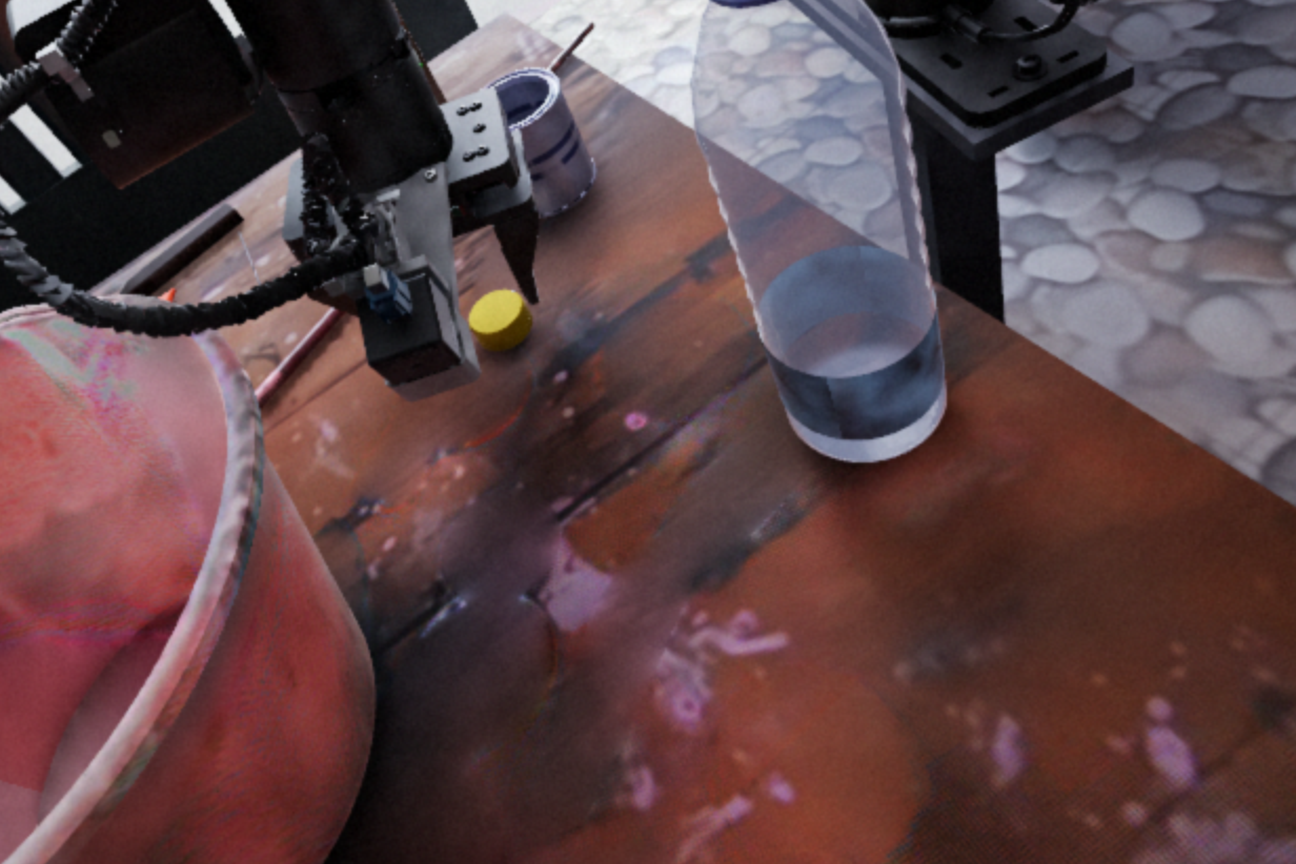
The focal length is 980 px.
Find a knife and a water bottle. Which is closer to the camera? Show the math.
Knife: at (188, 247), depth ≈ 66.6 cm
Water bottle: at (811, 282), depth ≈ 31.0 cm
Comparison: 31.0 < 66.6
Answer: water bottle
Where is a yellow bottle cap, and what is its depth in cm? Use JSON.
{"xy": [499, 314], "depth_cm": 50.2}
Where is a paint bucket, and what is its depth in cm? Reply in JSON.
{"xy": [55, 623], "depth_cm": 44.5}
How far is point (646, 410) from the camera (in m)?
0.444
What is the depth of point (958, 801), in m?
0.302
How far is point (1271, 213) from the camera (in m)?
1.181
